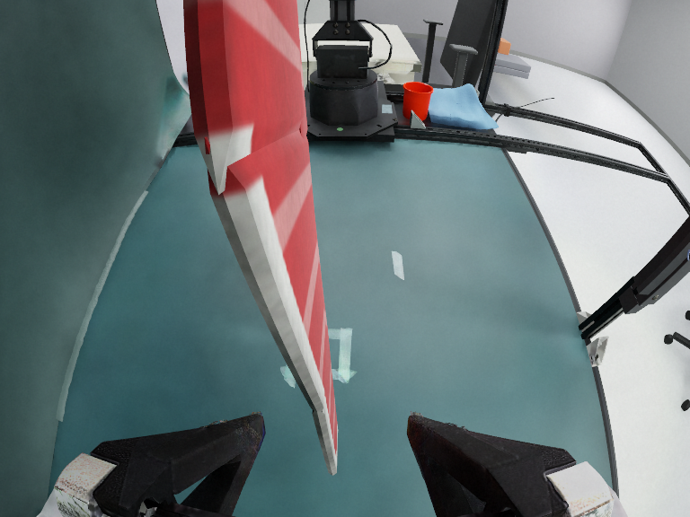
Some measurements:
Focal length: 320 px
[request] Is point (548, 233) less than 340mm from where the fingers end? Reply YES or NO.
[reply] NO.
[request] Is point (553, 386) less than 210mm from where the fingers end? Reply YES or NO.
[reply] NO.
[request] Is point (259, 480) less than 370mm from where the fingers end? Reply YES or NO.
[reply] YES.
